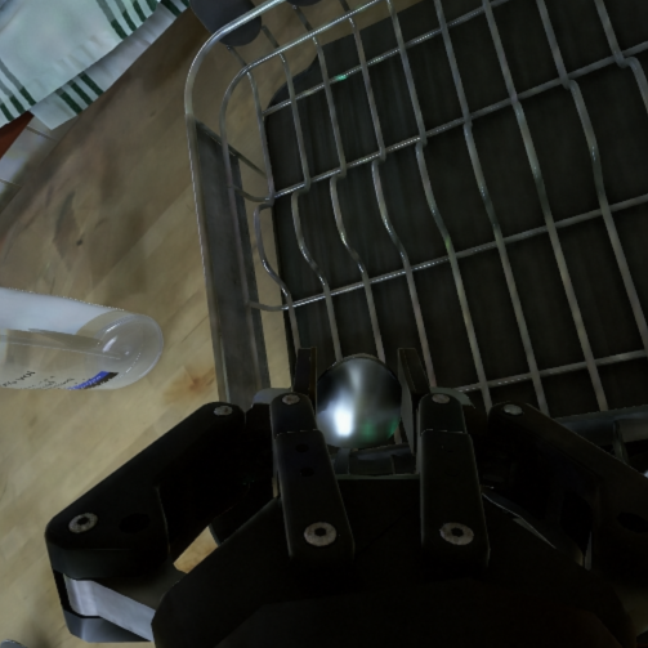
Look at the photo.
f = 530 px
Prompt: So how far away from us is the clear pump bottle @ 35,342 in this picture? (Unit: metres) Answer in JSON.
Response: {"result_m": 0.388}

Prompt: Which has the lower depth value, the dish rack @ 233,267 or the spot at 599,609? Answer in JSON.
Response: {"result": "spot at 599,609"}

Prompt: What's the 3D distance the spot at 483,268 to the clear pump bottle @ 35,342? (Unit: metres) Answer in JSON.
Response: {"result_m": 0.319}

